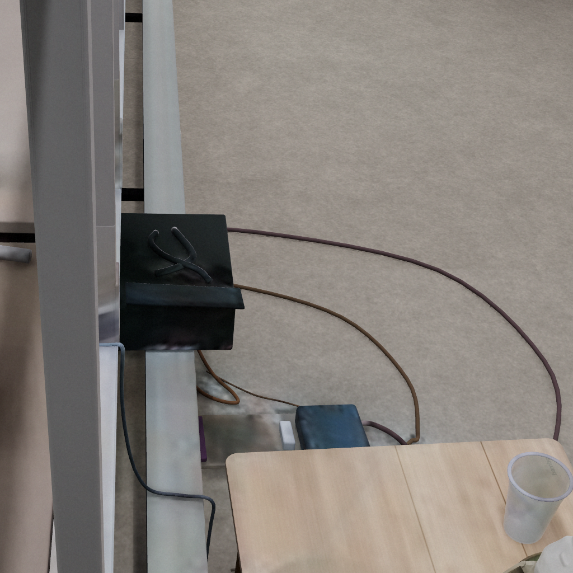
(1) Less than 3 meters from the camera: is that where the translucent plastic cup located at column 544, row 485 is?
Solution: Yes
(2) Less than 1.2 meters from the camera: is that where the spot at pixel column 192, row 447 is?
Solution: No
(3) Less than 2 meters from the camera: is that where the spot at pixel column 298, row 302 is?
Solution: No
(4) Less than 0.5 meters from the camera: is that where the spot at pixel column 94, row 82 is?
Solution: No
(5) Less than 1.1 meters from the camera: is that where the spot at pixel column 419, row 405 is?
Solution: No
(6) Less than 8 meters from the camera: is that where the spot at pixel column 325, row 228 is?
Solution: Yes
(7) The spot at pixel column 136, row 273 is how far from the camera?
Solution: Roughly 2.05 meters
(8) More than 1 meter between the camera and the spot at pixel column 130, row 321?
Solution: Yes
